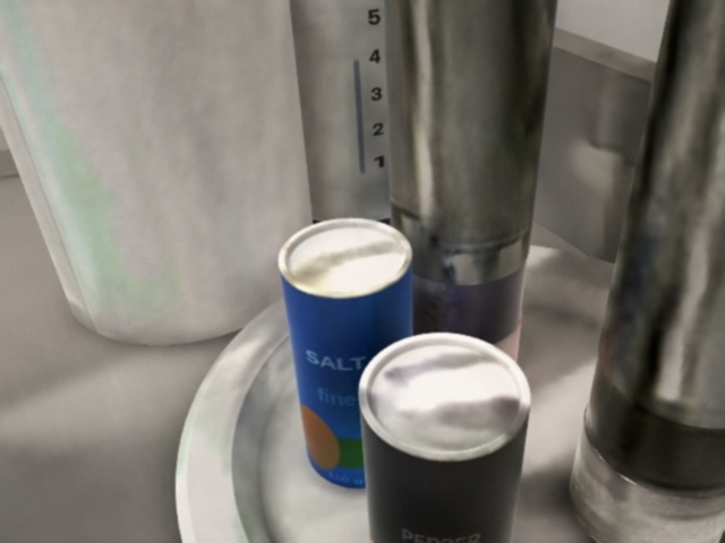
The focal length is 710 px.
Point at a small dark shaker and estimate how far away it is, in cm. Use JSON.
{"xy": [421, 444], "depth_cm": 15.9}
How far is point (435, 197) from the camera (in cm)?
21.9
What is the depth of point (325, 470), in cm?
25.2
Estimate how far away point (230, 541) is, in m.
0.223
